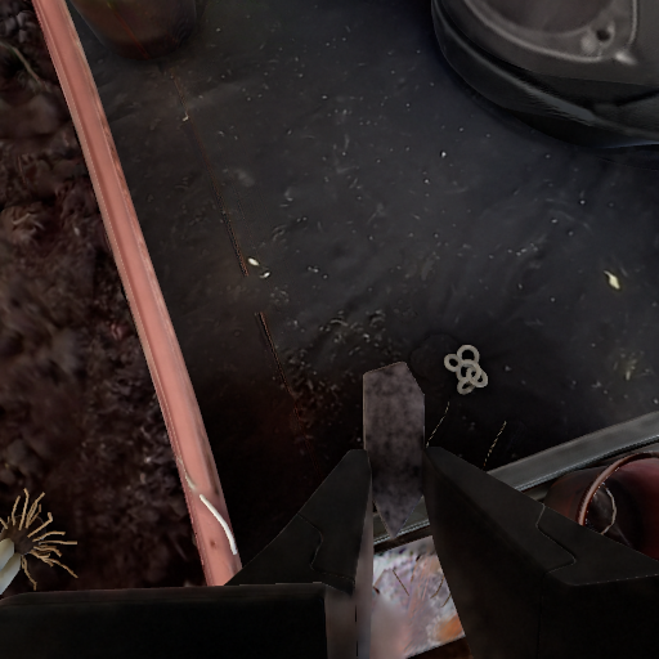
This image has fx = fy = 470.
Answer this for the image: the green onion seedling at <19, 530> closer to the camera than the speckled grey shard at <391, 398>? No
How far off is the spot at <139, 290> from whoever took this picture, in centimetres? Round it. 21cm
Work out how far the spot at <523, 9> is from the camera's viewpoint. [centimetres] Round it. 30cm
